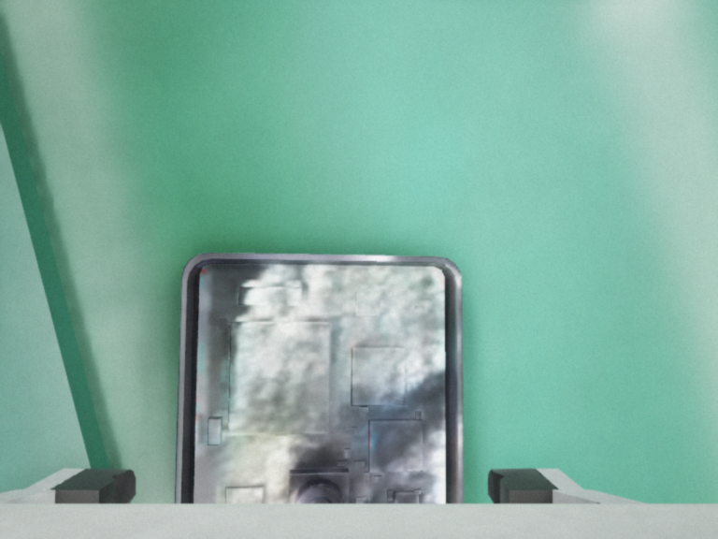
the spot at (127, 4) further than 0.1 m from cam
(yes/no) Yes
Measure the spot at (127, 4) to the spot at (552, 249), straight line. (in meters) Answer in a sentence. The actual distance between the spot at (127, 4) and the spot at (552, 249) is close to 0.152 m.
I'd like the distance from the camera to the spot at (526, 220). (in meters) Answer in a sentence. The photo places the spot at (526, 220) at a depth of 0.175 m.
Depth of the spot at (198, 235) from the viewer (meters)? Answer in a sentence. The scene depth at the spot at (198, 235) is 0.163 m.
